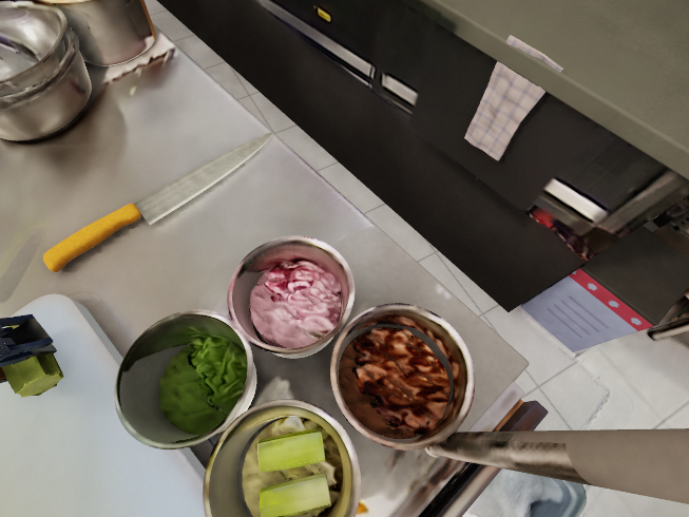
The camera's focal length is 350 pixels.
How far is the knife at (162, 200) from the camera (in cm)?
46.8
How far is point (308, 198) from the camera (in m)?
0.51
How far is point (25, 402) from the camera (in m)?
0.37
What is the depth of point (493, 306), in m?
1.34
